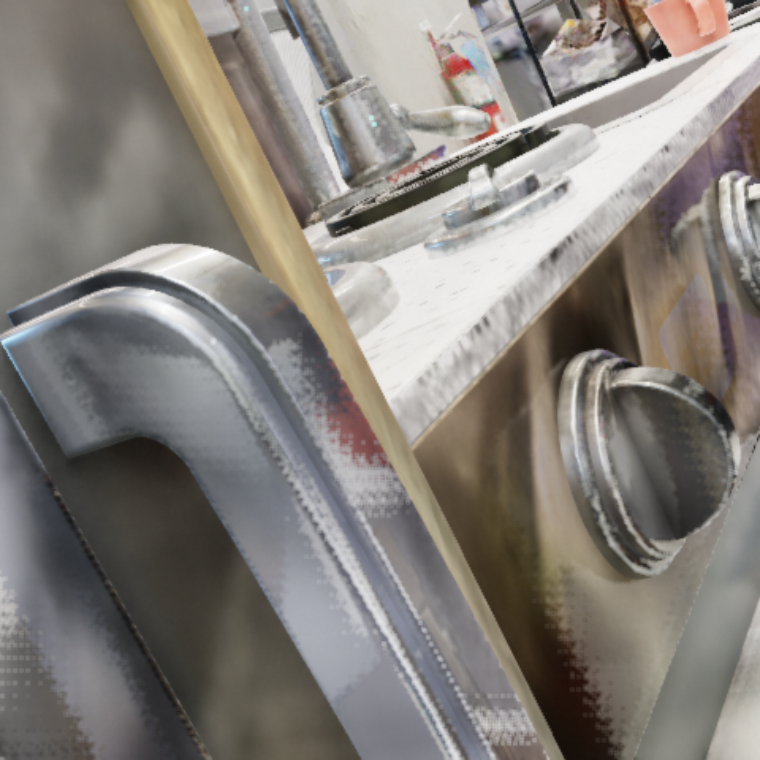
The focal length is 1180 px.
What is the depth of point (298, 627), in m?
0.145
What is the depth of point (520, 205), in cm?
35.9
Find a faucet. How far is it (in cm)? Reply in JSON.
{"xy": [300, 19], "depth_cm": 69.9}
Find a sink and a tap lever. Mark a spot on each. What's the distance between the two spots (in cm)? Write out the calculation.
Sink: at (648, 95), depth ≈ 76.5 cm
Tap lever: at (431, 125), depth ≈ 74.7 cm
Offset in the image plane ≈ 14.2 cm
Depth offset = 76.5 − 74.7 = 1.8 cm
Straight-line distance = √(offset in the image plane² + depth offset²) = √(14.2² + 1.8²) = 14.3 cm
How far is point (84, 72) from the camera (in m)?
0.170
